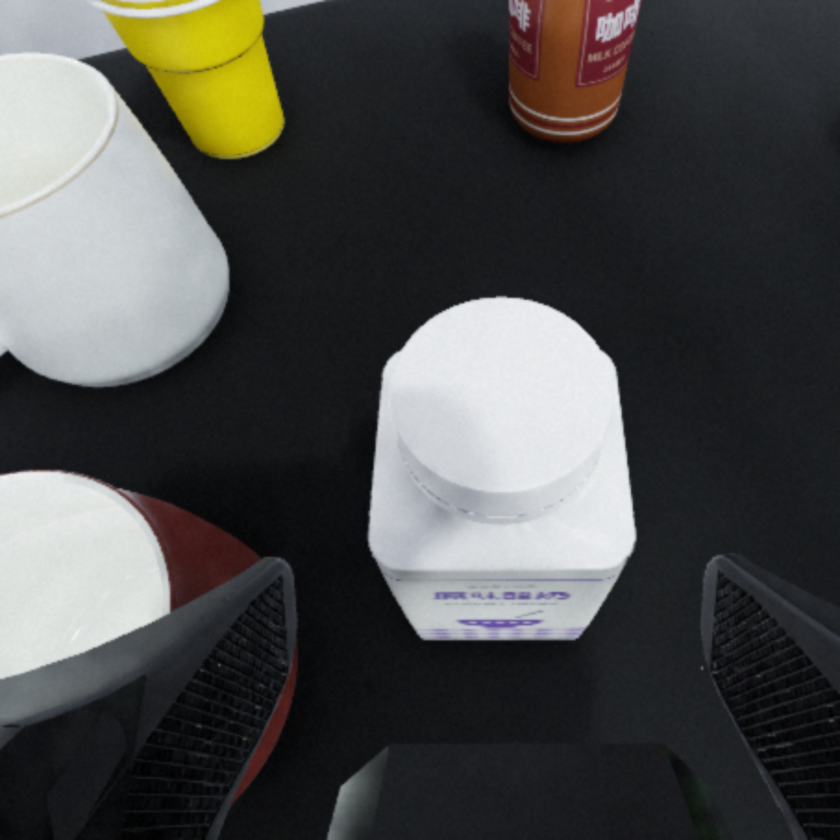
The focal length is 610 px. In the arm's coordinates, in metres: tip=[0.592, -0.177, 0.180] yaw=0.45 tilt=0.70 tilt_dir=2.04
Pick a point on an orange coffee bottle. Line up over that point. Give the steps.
Orange coffee bottle: at (561, 36)
Going straight down, the gripper lands at: (496, 645)
Error right in the picture ≈ 0.031 m
Error up in the picture ≈ 0.238 m
Picture right, in the arm's axes = (cos(yaw), sin(yaw)) = (cos(0.45), sin(0.45)) = (0.900, 0.435)
Picture up, in the arm's axes = (-sin(yaw), cos(yaw)) = (-0.435, 0.900)
Move = error right * picture right + error up * picture up = 0.031 * (0.900, 0.435) + 0.238 * (-0.435, 0.900) = (-0.076, 0.228) m
Target = tip + move = (0.592, -0.177) + (-0.076, 0.228) = (0.516, 0.051) m
Length of the move = sqrt((-0.076)^2 + 0.228^2) = 0.240 m
Lined up before moving (within 0.02 m)? 0.240 >= 0.02, so no
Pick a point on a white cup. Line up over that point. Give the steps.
White cup: at (13, 195)
Going straight down, the gripper lands at: (496, 645)
Error right in the picture ≈ -0.197 m
Error up in the picture ≈ 0.170 m
Picture right, in the arm's axes = (cos(yaw), sin(yaw)) = (cos(0.45), sin(0.45)) = (0.900, 0.435)
Picture up, in the arm's axes = (-sin(yaw), cos(yaw)) = (-0.435, 0.900)
Move = error right * picture right + error up * picture up = -0.197 * (0.900, 0.435) + 0.170 * (-0.435, 0.900) = (-0.251, 0.067) m
Target = tip + move = (0.592, -0.177) + (-0.251, 0.067) = (0.341, -0.110) m
Length of the move = sqrt((-0.251)^2 + 0.067^2) = 0.260 m
Lined up before moving (within 0.02 m)? 0.260 >= 0.02, so no
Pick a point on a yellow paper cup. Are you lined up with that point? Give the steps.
Yellow paper cup: at (182, 60)
Going straight down, the gripper lands at: (496, 645)
Error right in the picture ≈ -0.133 m
Error up in the picture ≈ 0.230 m
Picture right, in the arm's axes = (cos(yaw), sin(yaw)) = (cos(0.45), sin(0.45)) = (0.900, 0.435)
Picture up, in the arm's axes = (-sin(yaw), cos(yaw)) = (-0.435, 0.900)
Move = error right * picture right + error up * picture up = -0.133 * (0.900, 0.435) + 0.230 * (-0.435, 0.900) = (-0.220, 0.149) m
Target = tip + move = (0.592, -0.177) + (-0.220, 0.149) = (0.372, -0.028) m
Length of the move = sqrt((-0.220)^2 + 0.149^2) = 0.266 m
Lined up (within 0.02 m)? 0.266 >= 0.02, so no
